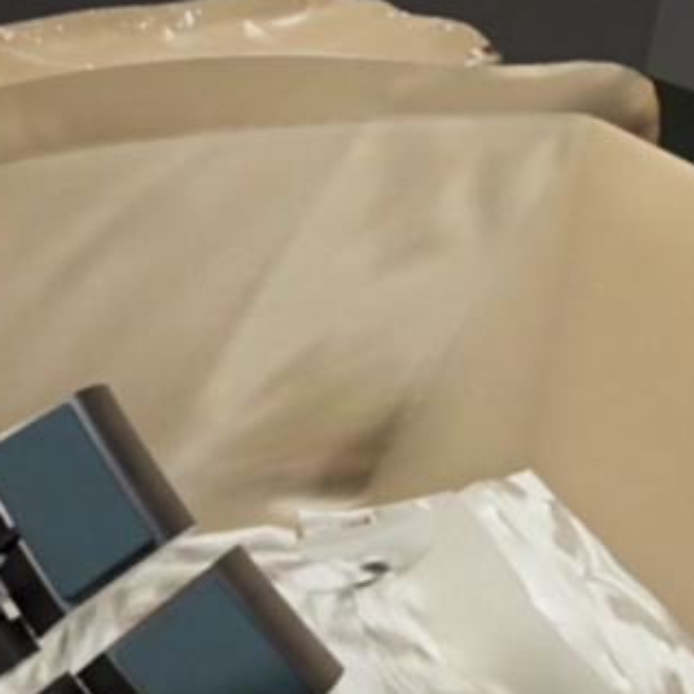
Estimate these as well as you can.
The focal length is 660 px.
Checking: how far is the surface at <62, 156> from my camera right now? Reply in plain English.
96 mm from the camera.
The surface at <642, 296> or the surface at <156, 469>: which one is nearer the camera? Reply in plain English.
The surface at <156, 469> is nearer the lens.
Which one is closer to the lens, the surface at <84, 14> or the surface at <611, 491>, in this image? Reply in plain English.
the surface at <611, 491>
distance from camera to the surface at <347, 163>? Reply in plain English.
The depth is 110 mm.
What is the Euclidean distance between the surface at <642, 296> and the surface at <611, 491>? Reply in plain English.
Around 45 mm, point to point.
The surface at <640, 465> — depth? Reply in plain English.
Around 121 mm.
what's the real distance the surface at <156, 469> to the surface at <84, 14>
Reply in plain English.
Close to 272 mm.
